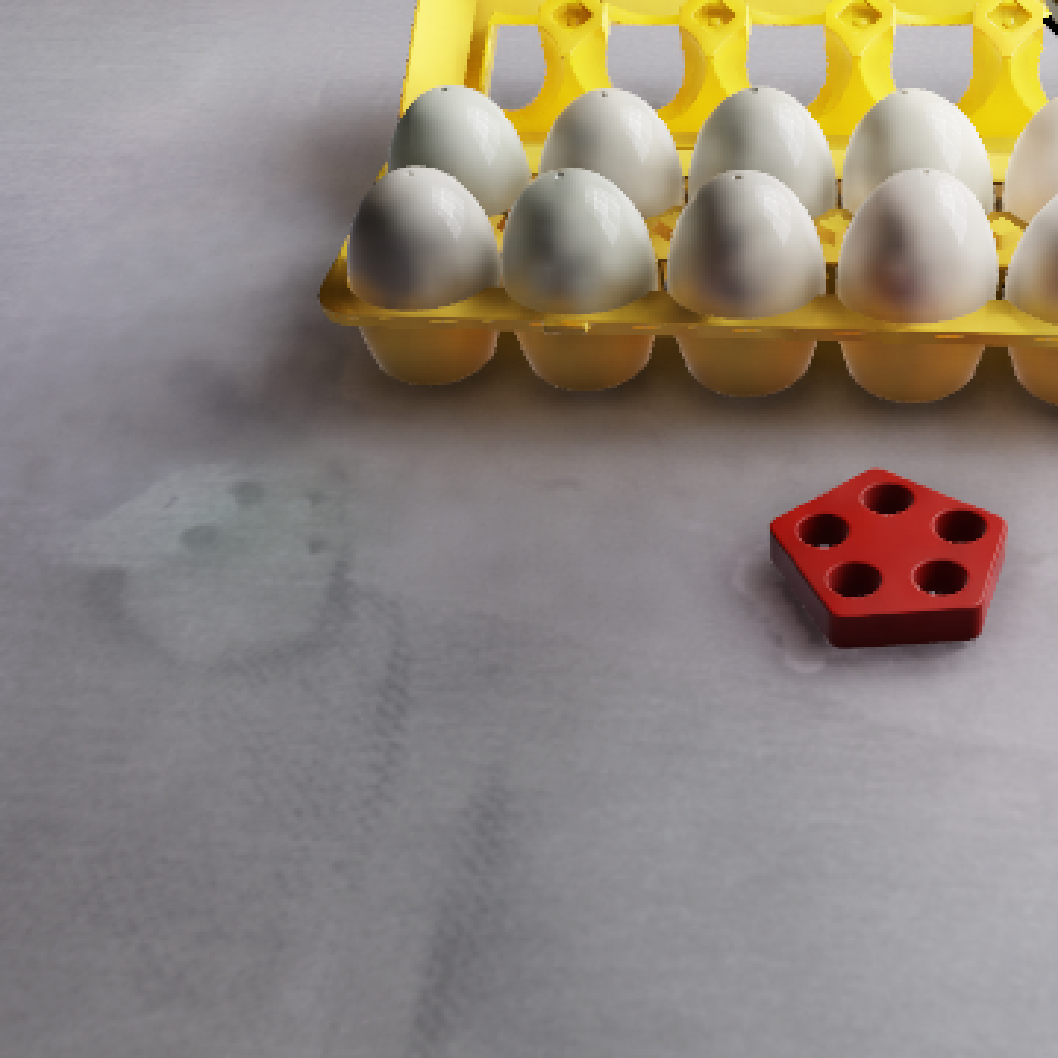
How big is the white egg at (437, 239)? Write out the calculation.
Actual size: about 3.9 cm
Edge pixels: (347, 239), (495, 239)
Size in the image = 495 - 347 = 148 px
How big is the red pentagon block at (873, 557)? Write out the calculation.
Actual size: about 5.2 cm
Edge pixels: (776, 564), (1004, 549)
Size in the image = sqrt((1004 - 776)^2 + (564 - 549)^2) = 228 px
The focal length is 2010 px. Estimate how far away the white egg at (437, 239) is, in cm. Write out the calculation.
Distance = focal length * actual size / size in the image = 2010 * 3.9 / 148 = 53.0 cm
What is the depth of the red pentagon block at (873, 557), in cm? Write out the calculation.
Distance = focal length * actual size / size in the image = 2010 * 5.2 / 228 = 45.8 cm
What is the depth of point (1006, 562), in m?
0.470
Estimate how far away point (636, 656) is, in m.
0.454
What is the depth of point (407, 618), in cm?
47.0
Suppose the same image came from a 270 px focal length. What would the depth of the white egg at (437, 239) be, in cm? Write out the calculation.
Distance = focal length * actual size / size in the image = 270 * 3.9 / 148 = 7.1 cm
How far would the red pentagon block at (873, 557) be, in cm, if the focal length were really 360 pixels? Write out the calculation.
Distance = focal length * actual size / size in the image = 360 * 5.2 / 228 = 8.2 cm
